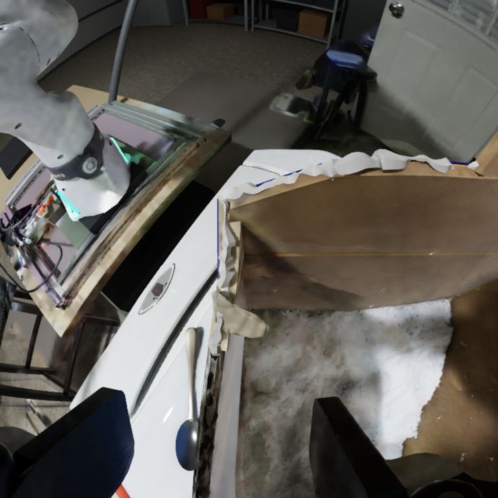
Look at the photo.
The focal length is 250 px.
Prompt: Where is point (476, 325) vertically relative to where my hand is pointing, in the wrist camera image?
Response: up: 0.5 cm

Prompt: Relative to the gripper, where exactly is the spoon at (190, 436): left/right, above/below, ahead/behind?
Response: left: 6.1 cm, down: 15.4 cm and forward: 19.7 cm

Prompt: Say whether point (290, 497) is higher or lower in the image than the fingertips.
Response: lower

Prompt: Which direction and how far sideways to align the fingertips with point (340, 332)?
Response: right: 7.5 cm

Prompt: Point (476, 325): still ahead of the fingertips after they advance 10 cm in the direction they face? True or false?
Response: false

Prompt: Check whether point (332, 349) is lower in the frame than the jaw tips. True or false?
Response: false

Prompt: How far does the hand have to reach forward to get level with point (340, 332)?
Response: 11.5 cm

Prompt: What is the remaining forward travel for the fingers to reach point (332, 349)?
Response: 11.8 cm

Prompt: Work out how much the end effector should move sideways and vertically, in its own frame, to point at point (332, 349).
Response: right: 7.1 cm and down: 1.6 cm

